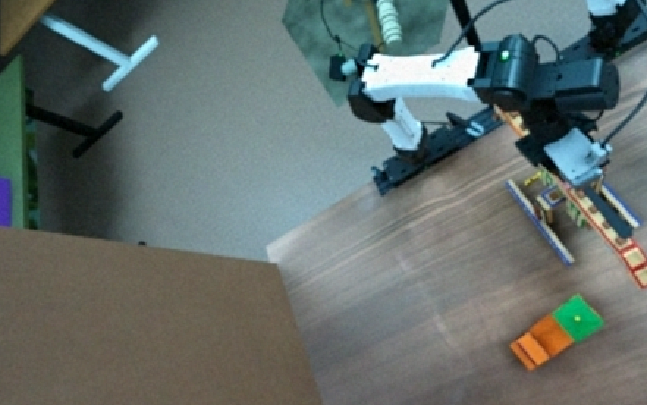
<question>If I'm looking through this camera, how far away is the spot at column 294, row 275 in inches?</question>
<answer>47.6</answer>
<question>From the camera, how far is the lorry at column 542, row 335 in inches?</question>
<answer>32.3</answer>
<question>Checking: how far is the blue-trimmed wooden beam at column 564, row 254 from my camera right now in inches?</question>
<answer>32.6</answer>
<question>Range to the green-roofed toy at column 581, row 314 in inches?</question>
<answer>28.3</answer>
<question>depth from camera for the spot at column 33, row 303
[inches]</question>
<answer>25.1</answer>
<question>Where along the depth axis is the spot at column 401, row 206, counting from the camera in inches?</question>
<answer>42.4</answer>
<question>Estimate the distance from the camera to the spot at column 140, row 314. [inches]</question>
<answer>30.5</answer>
